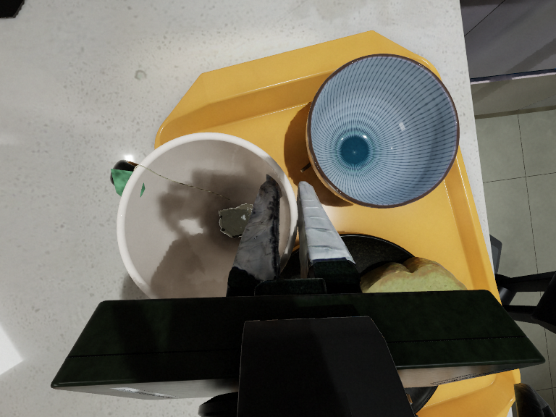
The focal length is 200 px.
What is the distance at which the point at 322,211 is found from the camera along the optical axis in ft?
0.302

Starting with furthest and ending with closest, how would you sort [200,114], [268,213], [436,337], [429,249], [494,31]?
[494,31]
[429,249]
[200,114]
[268,213]
[436,337]

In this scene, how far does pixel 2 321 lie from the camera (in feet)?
0.669

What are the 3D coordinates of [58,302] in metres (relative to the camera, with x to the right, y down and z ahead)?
(-0.228, 0.098, 0.206)

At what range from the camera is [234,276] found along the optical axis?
6.6 centimetres

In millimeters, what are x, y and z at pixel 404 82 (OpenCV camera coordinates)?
(105, -105, 164)

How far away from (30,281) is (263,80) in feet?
1.022

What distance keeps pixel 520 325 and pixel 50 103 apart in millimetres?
1975

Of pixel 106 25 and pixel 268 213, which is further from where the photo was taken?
pixel 106 25

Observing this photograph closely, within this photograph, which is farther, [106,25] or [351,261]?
[106,25]

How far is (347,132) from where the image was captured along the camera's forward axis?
0.199 metres

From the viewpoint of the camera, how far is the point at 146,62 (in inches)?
8.19

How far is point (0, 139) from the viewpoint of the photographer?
20.3cm

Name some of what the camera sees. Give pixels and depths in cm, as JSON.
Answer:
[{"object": "blue striped bowl", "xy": [397, 147], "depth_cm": 19.2}]

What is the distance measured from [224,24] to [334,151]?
0.179 m

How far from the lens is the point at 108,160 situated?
20.7 cm

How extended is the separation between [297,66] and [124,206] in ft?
0.601

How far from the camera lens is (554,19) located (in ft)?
1.382
